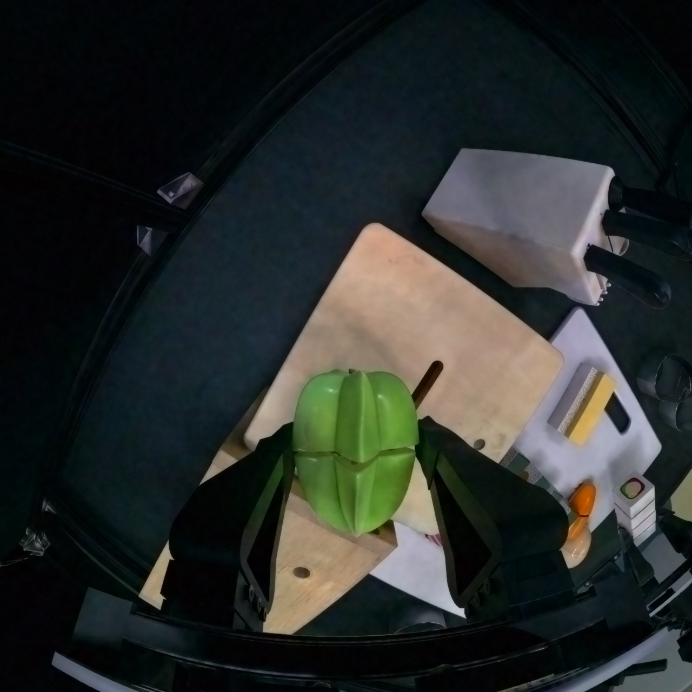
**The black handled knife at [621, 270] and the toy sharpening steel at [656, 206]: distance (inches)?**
1.9 inches

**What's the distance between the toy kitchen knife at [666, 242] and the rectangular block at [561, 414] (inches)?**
8.3 inches

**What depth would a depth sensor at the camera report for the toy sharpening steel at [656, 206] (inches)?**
4.8 inches

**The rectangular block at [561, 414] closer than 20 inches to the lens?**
yep

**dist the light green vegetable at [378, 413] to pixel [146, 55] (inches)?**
8.6 inches

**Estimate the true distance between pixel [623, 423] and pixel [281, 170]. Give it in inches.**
18.2 inches

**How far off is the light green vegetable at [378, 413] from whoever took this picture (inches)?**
5.1 inches

